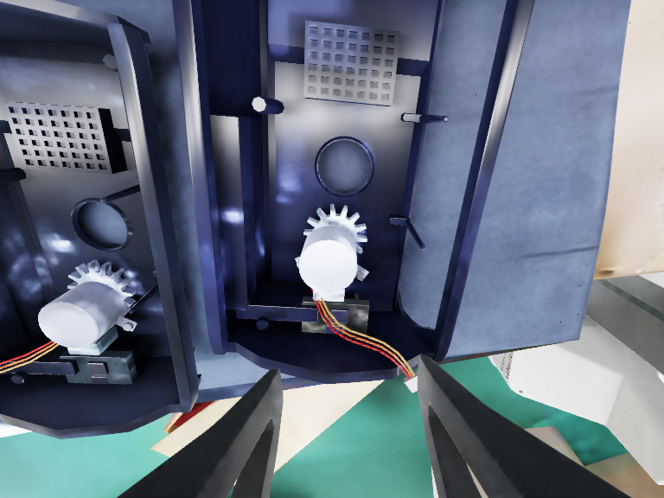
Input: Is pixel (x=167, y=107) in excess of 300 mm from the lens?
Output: no
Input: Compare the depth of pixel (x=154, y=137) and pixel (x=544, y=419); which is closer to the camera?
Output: pixel (x=154, y=137)
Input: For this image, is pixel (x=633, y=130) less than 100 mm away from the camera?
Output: no
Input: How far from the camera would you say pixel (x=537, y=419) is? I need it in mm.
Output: 1387 mm
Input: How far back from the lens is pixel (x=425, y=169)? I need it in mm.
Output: 181 mm
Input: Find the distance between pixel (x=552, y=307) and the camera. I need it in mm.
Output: 213 mm
